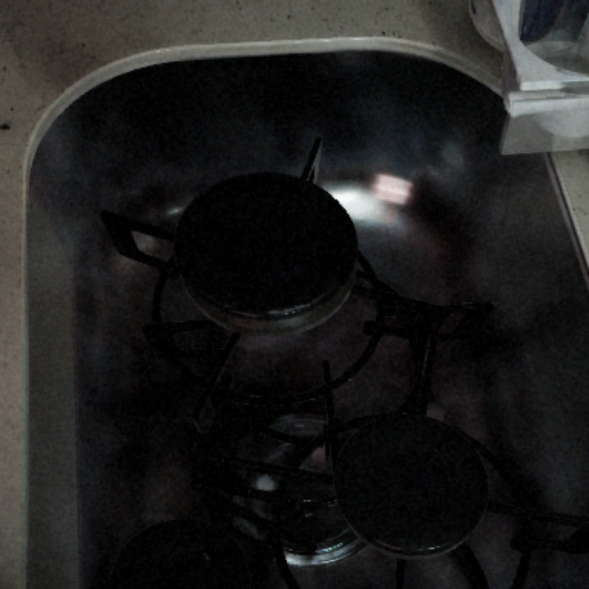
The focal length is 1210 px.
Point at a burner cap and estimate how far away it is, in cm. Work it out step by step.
Location: (384, 480)
Opposite edges: (334, 484), (488, 484)
Size in the image = 488 − 334 = 154 px
Physical size ≈ 7.5 cm
Distance = focal length × physical size ÷ size in the image = 1210 × 7.5 ÷ 154 = 58.9 cm
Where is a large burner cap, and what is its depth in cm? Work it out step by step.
Location: (236, 250)
Opposite edges: (173, 246), (358, 246)
Size in the image = 358 − 173 = 185 px
Physical size ≈ 10.1 cm
Distance = focal length × physical size ÷ size in the image = 1210 × 10.1 ÷ 185 = 66.1 cm
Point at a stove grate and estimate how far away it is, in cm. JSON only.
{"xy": [126, 241], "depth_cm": 70.8}
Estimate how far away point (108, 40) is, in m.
0.714
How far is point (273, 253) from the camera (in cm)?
65.5
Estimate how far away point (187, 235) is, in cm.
65.9
